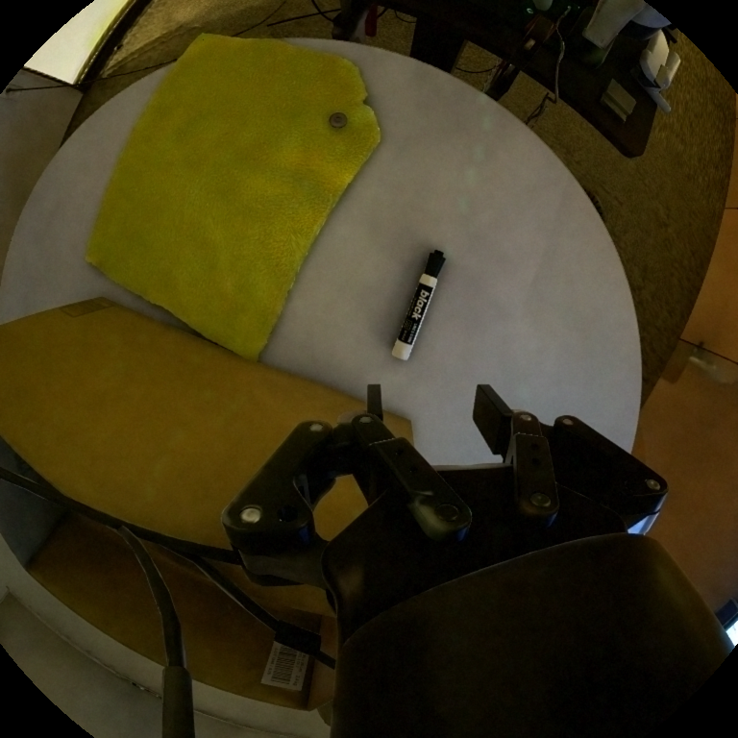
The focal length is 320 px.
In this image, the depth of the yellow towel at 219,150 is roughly 27cm.
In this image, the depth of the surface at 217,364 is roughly 31cm.
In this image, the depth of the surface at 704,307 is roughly 90cm.
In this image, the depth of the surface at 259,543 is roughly 7cm.
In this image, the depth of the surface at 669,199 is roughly 82cm.
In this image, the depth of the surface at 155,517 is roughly 13cm.
